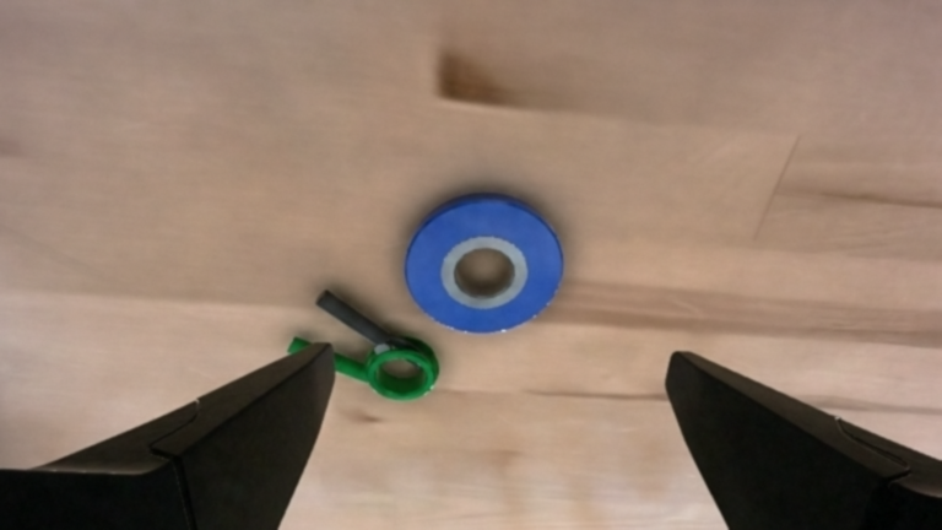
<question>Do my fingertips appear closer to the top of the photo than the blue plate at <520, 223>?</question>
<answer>No.</answer>
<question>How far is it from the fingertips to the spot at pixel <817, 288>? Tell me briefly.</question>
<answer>Looks like 17.3 cm.</answer>
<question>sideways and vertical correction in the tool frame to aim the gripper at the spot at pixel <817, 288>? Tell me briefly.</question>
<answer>Shift 14.6 cm right and 1.5 cm down.</answer>
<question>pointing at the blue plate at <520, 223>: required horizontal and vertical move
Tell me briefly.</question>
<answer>1.0 cm right and 2.0 cm up should do it.</answer>
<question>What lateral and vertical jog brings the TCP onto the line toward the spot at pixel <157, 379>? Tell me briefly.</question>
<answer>Roughly 16.2 cm left and 6.4 cm down.</answer>
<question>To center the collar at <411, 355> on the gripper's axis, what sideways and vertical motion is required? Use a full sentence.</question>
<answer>It's 3.5 cm left and 4.2 cm down in the gripper's frame.</answer>
